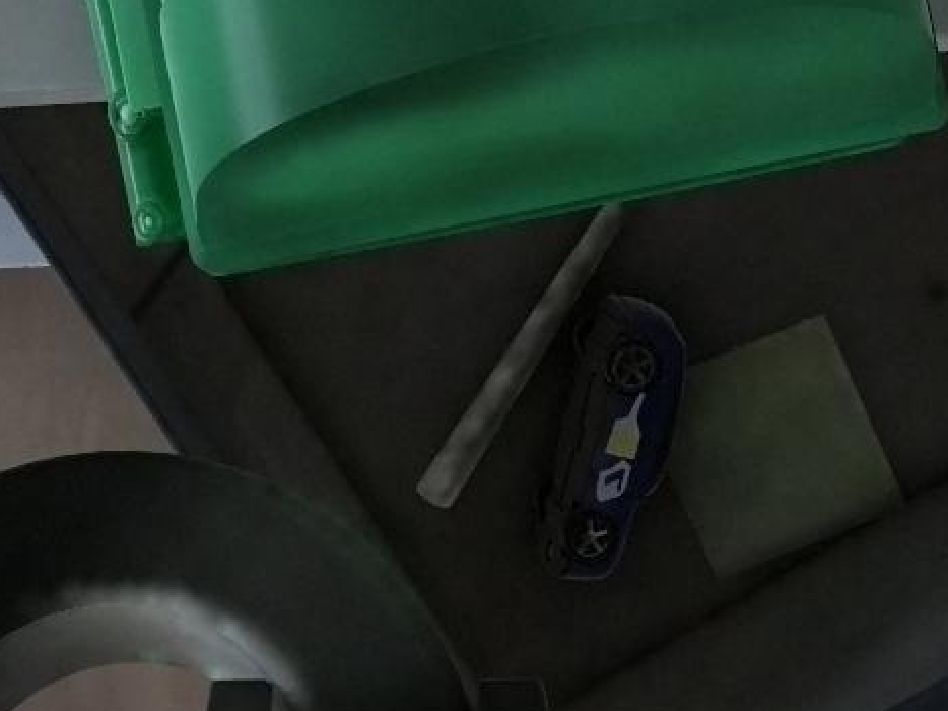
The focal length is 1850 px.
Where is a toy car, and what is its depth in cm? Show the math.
Location: (642, 344)
Endpoints: (576, 578), (644, 300)
Apparent size = sqrt((644 - 576)^2 + (578 - 300)^2) = 286 px
Physical size: about 6.8 cm
Depth = focal length * physical size / apparent size = 1850 * 6.8 / 286 = 44.0 cm
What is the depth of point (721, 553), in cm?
46.5
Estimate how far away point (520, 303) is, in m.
0.461
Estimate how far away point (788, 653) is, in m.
0.425
